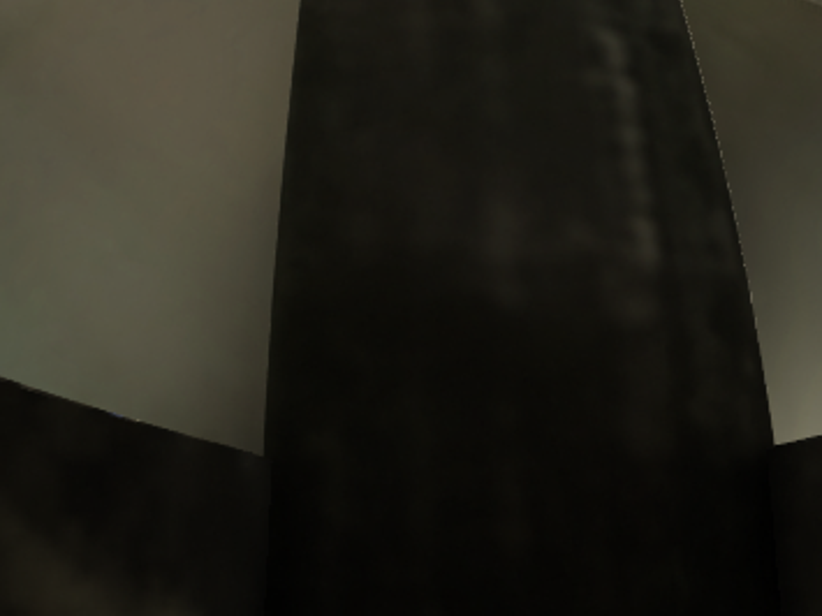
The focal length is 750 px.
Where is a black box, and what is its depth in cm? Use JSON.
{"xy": [512, 10], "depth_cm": 9.6}
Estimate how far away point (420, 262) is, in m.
0.080
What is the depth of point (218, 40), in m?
0.160
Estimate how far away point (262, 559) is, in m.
0.064
